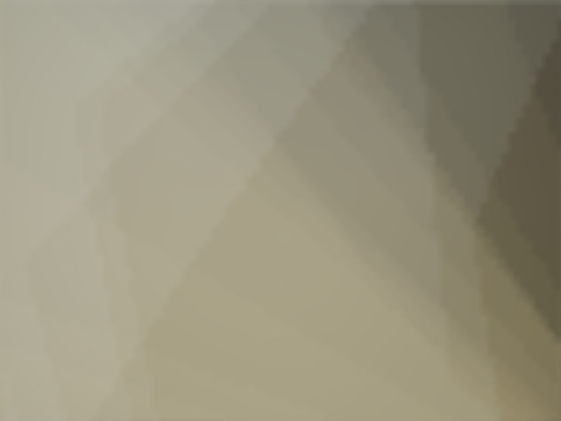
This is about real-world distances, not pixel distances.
the spot at pixel (125, 332) distance from the spot at pixel (49, 389): 0.2 meters.
z offset the spot at pixel (479, 353) from the spot at pixel (104, 413): 0.5 meters.
measured distance the spot at pixel (243, 110) to the spot at pixel (479, 353): 0.9 meters.
depth reading for the spot at pixel (88, 374): 2.8 meters.
